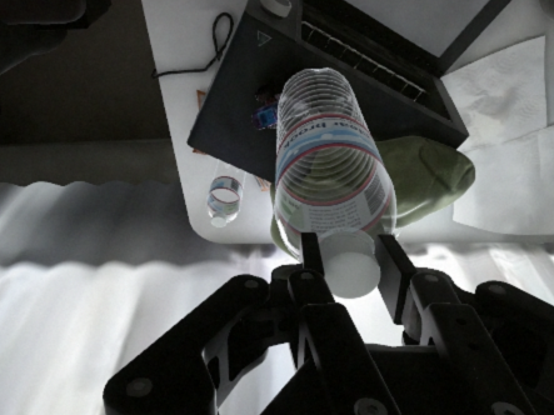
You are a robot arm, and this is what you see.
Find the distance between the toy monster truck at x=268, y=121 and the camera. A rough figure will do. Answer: The toy monster truck at x=268, y=121 sits about 50 centimeters away.
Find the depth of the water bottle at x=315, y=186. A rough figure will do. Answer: Somewhere near 18 centimeters.
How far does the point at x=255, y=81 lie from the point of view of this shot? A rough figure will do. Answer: 50 centimeters from the camera.
